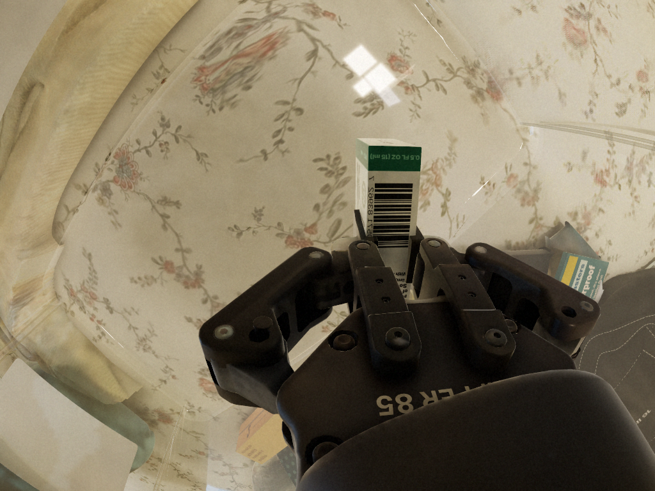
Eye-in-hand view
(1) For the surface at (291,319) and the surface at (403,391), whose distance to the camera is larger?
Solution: The surface at (291,319) is farther.
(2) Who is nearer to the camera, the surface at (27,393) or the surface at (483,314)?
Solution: The nearer one is the surface at (483,314).
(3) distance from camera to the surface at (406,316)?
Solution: About 8.1 cm from the camera.
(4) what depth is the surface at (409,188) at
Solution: 13.0 cm.
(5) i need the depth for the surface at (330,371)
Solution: The depth is 7.5 cm.
